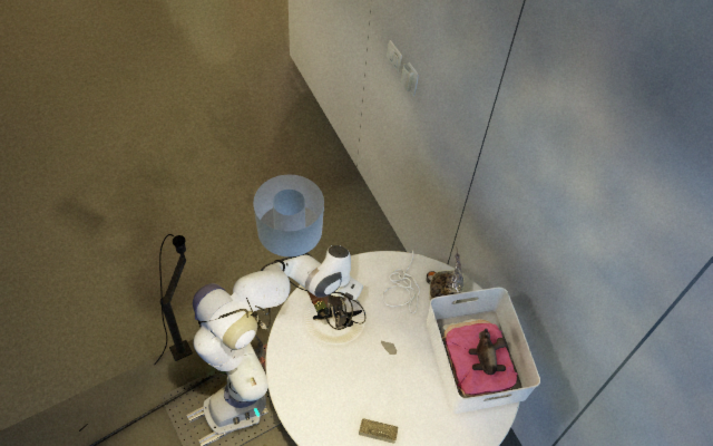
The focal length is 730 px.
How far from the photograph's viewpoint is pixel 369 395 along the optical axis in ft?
8.242

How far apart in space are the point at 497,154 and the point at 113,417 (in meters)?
1.739

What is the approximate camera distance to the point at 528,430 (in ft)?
11.225

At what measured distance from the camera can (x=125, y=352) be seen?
3.718 metres

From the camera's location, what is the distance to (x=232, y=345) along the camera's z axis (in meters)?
2.030

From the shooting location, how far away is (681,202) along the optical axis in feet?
6.528

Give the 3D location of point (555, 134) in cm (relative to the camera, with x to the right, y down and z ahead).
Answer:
(66.6, -29.6, 243.1)

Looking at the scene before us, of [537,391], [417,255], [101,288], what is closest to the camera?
[417,255]

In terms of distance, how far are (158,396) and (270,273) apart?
86.2 cm

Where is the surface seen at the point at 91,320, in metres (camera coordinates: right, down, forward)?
(-1.389, 0.512, 3.811)

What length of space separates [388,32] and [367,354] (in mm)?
1580

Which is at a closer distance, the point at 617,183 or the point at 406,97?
the point at 617,183

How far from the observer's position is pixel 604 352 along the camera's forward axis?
2.595 meters

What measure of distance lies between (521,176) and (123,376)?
1667mm

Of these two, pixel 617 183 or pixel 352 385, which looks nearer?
pixel 617 183

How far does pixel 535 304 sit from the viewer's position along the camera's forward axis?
295.2cm

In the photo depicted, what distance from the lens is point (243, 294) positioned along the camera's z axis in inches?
81.62

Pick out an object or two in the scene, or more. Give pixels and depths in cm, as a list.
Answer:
- brown plush toy (488, 354): 246.5 cm
- white storage bin (505, 318): 263.7 cm
- clear bag (446, 281): 260.5 cm
- pink cloth (460, 350): 253.6 cm
